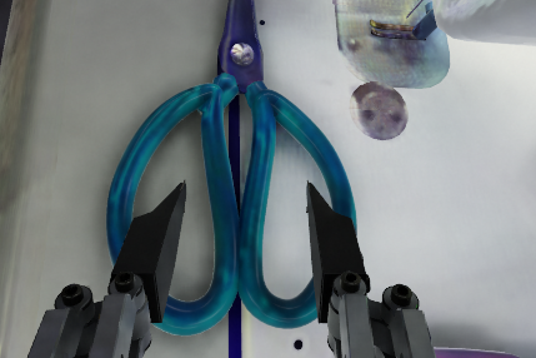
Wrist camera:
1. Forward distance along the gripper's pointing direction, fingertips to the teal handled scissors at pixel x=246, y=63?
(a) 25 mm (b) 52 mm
b
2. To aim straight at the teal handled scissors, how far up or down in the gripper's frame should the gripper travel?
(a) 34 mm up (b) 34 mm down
a
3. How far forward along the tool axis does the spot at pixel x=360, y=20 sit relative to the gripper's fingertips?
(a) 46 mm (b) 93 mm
b
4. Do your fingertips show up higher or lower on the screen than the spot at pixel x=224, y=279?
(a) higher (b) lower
a
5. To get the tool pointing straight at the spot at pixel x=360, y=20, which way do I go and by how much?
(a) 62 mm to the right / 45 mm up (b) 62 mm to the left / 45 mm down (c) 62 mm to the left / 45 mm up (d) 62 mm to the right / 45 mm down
a
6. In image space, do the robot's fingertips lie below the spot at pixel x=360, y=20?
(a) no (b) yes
b
